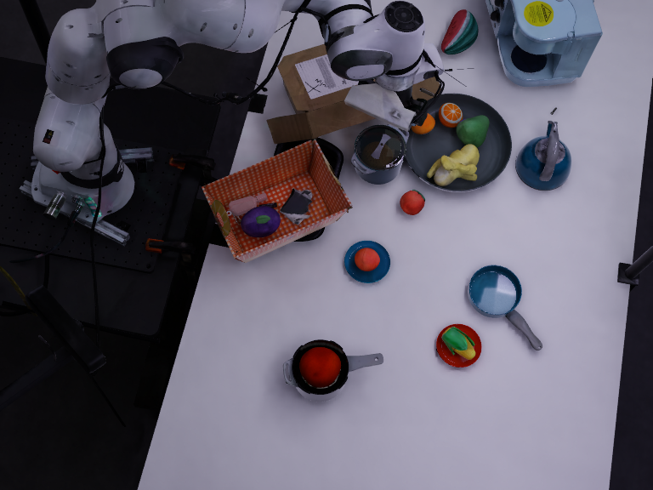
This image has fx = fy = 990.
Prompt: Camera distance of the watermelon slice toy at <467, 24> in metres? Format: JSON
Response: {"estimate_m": 2.31}

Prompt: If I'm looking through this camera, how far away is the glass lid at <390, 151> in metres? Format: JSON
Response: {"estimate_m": 2.15}

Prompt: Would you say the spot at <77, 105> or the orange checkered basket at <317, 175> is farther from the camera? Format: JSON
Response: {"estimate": "orange checkered basket at <317, 175>"}

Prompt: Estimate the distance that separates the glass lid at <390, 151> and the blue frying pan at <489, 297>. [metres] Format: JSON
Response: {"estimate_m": 0.38}

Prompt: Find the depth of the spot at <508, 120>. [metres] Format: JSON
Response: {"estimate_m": 2.29}

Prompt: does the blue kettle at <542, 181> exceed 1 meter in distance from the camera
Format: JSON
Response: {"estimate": true}

